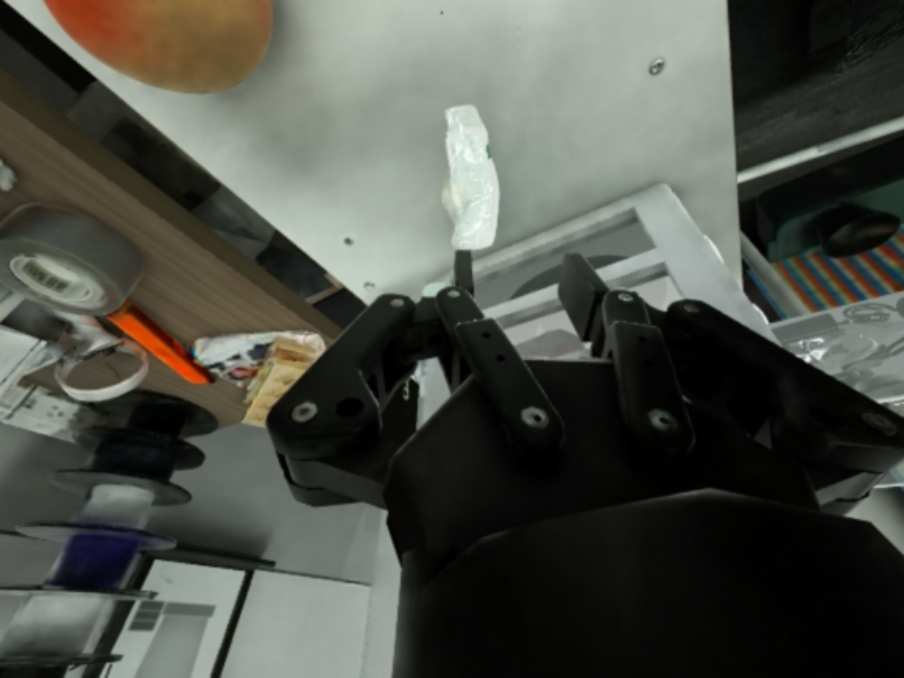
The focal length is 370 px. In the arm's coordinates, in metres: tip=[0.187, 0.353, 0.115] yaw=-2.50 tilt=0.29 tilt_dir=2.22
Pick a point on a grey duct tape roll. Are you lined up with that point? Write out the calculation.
Grey duct tape roll: pixel (74, 265)
Spot straight below the gripper: (496, 157)
Gap right in the picture ≈ -0.386 m
Gap up in the picture ≈ -0.129 m
Picture right, in the arm's axes = (cos(yaw), sin(yaw)) = (cos(-2.50), sin(-2.50)) = (-0.801, -0.598)
Picture up, in the arm's axes = (-sin(yaw), cos(yaw)) = (0.598, -0.801)
Move = gap right · picture right + gap up · picture up = -0.386 · (-0.801, -0.598) + (-0.129) · (0.598, -0.801) = (0.232, 0.334) m
New position = tip + move = (0.187, 0.353) + (0.232, 0.334) = (0.419, 0.687) m
Distance to move = √(0.232² + 0.334²) = 0.407 m
Lined up (within 0.02 m)? 0.407 ≥ 0.02, so no
